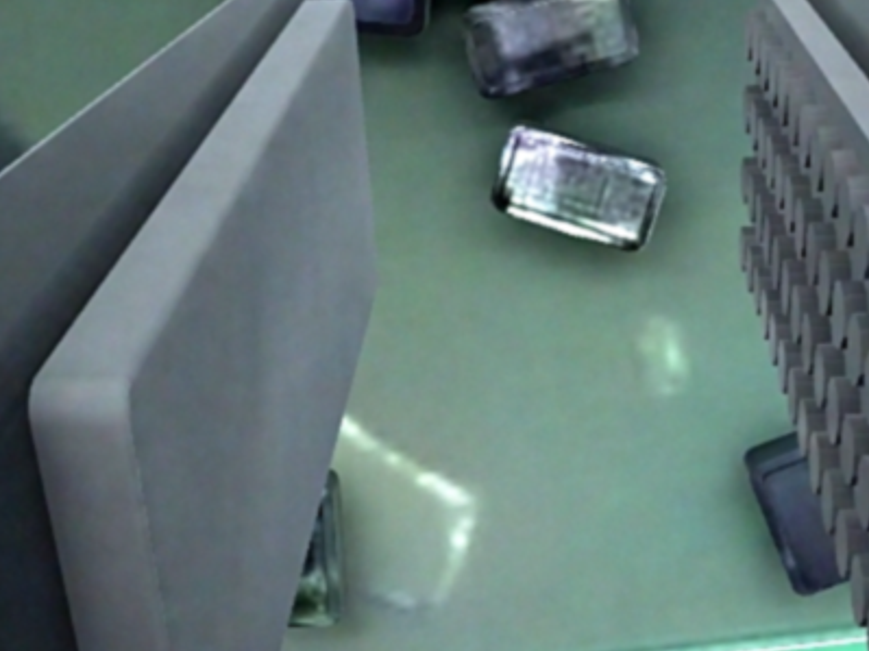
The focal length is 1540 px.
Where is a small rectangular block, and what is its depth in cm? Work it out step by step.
Pixel: (608, 212)
Edge pixels: (499, 161), (657, 210)
Span in the image = √((657 - 499)² + (210 - 161)²) = 165 px
Real span ≈ 2.7 cm
Depth = focal length · real span / span in the image = 1540 · 2.7 / 165 = 25.2 cm
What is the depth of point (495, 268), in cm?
27.1
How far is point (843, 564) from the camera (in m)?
0.070
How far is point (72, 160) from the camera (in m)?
0.065
